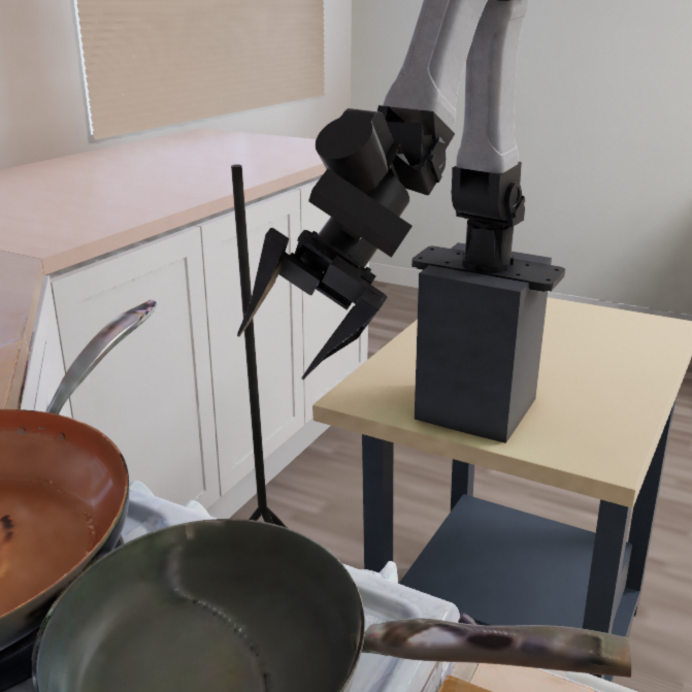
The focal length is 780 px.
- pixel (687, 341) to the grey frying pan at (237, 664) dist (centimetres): 110.6
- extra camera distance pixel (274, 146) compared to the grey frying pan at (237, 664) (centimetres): 192.3
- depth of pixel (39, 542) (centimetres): 62.9
